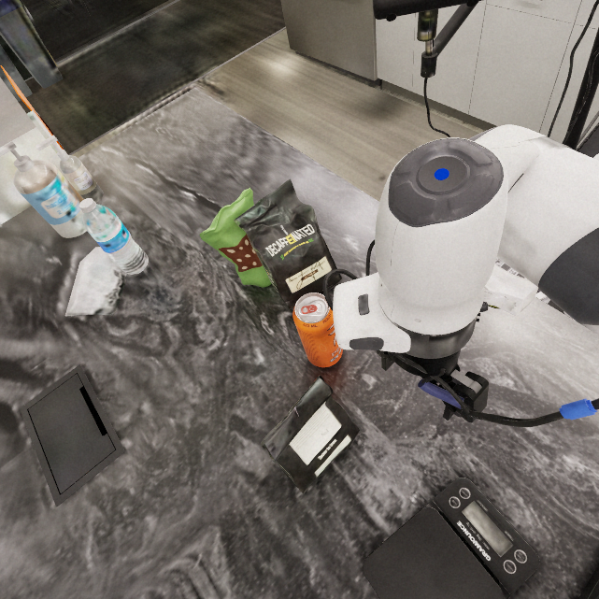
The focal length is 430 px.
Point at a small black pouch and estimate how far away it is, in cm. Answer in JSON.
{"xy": [324, 421], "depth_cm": 64.0}
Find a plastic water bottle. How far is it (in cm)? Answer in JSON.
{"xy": [126, 260], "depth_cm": 94.4}
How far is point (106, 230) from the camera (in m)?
0.869
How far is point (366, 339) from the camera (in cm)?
38.3
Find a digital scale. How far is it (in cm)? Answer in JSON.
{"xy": [434, 572], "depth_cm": 54.3}
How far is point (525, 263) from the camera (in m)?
0.316
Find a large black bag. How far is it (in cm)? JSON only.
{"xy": [290, 250], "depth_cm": 77.9}
